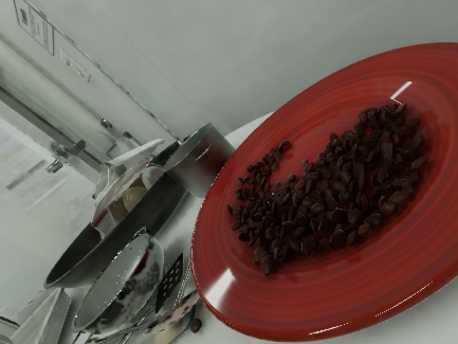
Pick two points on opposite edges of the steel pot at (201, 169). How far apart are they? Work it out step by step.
Physical size ≈ 8.5 cm
Edges: (181, 185), (219, 133)
Size in the image = √((219 - 181)² + (185 - 133)²) = 64 px
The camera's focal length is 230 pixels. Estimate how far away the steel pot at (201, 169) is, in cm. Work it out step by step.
Distance from the camera = focal length × physical size / size in the image = 230 × 8.5 / 64 = 30.5 cm
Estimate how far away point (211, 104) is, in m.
0.640
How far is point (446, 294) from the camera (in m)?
0.090
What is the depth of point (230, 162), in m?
0.291
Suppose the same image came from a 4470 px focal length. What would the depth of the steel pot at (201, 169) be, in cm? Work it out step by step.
Distance from the camera = focal length × physical size / size in the image = 4470 × 8.5 / 64 = 593.7 cm
